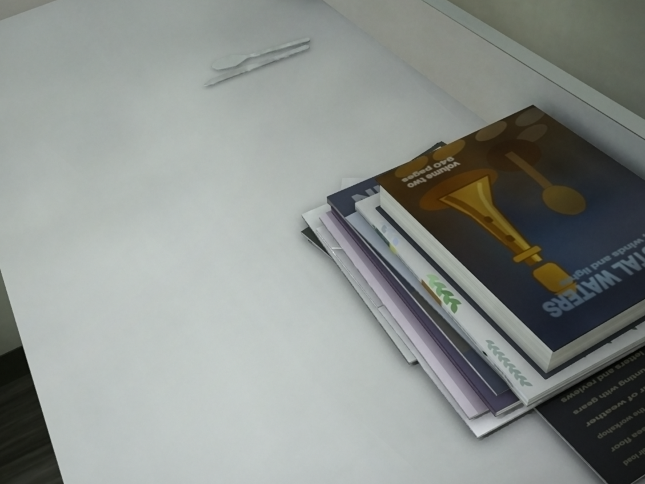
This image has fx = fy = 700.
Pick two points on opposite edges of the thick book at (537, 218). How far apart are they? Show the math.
Physical span ≈ 23.8 cm
Edge pixels: (458, 139), (641, 323)
Span in the image = √((641 - 458)² + (323 - 139)²) = 260 px
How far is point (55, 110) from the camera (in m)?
0.99
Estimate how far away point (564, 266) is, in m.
0.56
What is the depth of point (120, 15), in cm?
115.8
